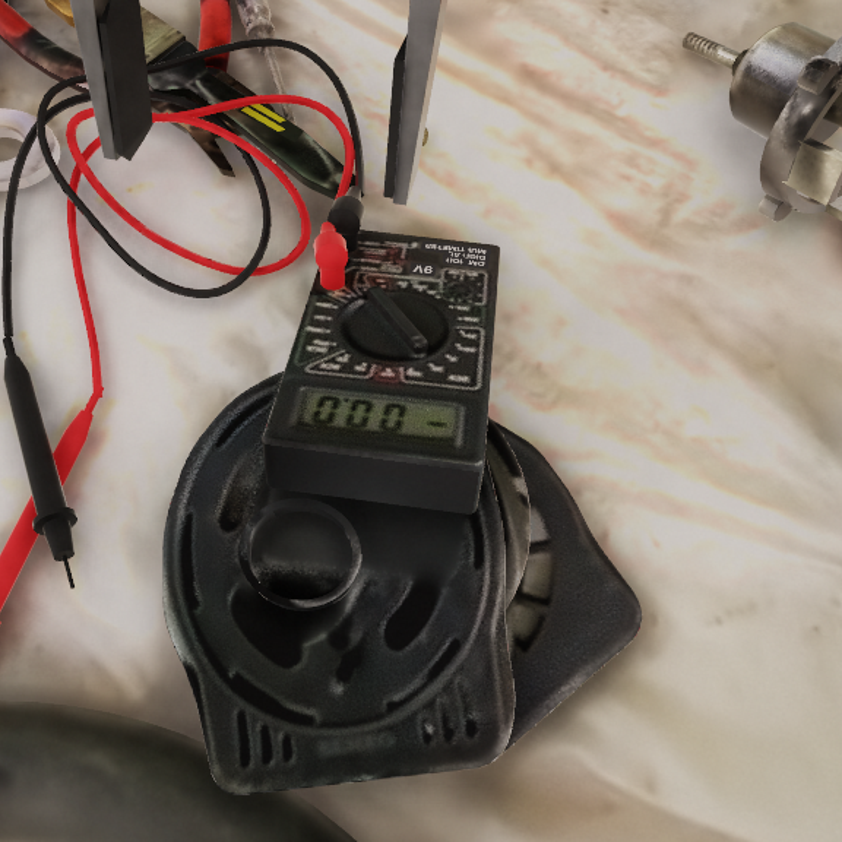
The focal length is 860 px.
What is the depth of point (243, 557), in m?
0.271
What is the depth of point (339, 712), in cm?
26.8
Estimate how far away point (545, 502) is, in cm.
31.4
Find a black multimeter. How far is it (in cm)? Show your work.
Position in the image: (396, 306)
Edge pixels: (296, 334), (492, 360)
Size in the image = √((492 − 296)² + (360 − 334)²) = 198 px
Physical size ≈ 6.8 cm
Distance from the camera = focal length × physical size / size in the image = 860 × 6.8 / 198 = 29.5 cm
